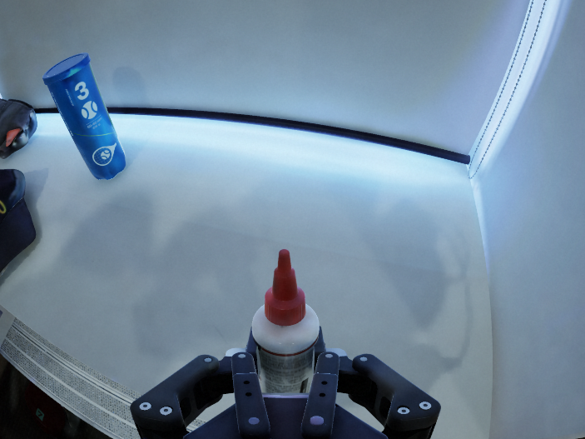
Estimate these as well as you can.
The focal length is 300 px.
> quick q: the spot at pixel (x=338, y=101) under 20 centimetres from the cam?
No
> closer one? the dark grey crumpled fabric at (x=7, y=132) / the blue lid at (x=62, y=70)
blue lid
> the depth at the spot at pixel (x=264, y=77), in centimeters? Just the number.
42.1
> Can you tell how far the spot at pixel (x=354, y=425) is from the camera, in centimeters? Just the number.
10.4
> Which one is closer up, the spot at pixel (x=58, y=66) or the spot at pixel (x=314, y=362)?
spot at pixel (x=314, y=362)
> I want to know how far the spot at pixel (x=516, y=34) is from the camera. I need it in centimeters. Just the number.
25.8
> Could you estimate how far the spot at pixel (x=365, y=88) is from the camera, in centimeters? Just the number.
39.5
